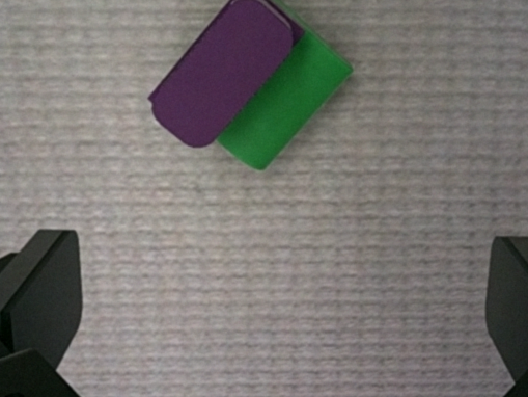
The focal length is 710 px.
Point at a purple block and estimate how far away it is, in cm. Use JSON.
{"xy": [249, 30], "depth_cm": 26.2}
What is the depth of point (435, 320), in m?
0.381
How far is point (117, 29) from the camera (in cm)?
33.8
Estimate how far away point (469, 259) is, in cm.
37.3
